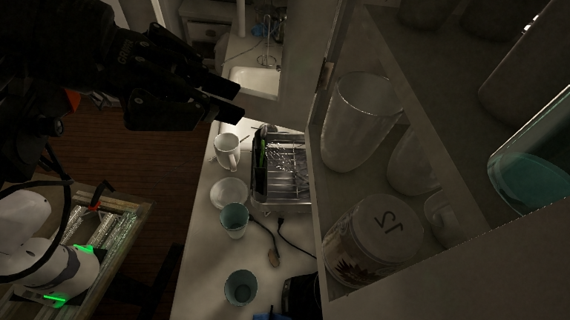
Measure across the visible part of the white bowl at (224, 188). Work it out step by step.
Actual size ≈ 13.9 cm
Opposite edges: (210, 196), (247, 187)
Size in the image = √((247 - 210)² + (196 - 187)²) = 38 px
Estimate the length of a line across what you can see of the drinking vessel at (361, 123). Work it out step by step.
Actual size ≈ 15.2 cm
Opposite edges: (348, 171), (376, 74)
Size in the image = √((376 - 348)² + (171 - 74)²) = 101 px
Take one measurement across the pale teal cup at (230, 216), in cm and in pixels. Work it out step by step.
Actual size ≈ 9.0 cm
Opposite edges: (219, 216), (248, 216)
Size in the image = 248 - 219 = 29 px
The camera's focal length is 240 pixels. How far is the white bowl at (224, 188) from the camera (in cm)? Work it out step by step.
Depth = focal length · actual size / size in the image = 240 · 13.9 / 38 = 87.8 cm
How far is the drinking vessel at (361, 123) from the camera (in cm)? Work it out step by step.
Depth = focal length · actual size / size in the image = 240 · 15.2 / 101 = 36.1 cm
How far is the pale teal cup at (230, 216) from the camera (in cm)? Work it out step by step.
Depth = focal length · actual size / size in the image = 240 · 9.0 / 29 = 74.5 cm
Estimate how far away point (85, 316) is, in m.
0.75
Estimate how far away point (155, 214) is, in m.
1.75
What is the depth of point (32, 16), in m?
0.15
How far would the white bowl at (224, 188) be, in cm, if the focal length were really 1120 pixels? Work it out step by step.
Depth = focal length · actual size / size in the image = 1120 · 13.9 / 38 = 409.7 cm
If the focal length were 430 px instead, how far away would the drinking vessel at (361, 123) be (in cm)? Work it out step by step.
Depth = focal length · actual size / size in the image = 430 · 15.2 / 101 = 64.7 cm
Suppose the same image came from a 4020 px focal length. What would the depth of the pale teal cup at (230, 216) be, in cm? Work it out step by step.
Depth = focal length · actual size / size in the image = 4020 · 9.0 / 29 = 1247.6 cm
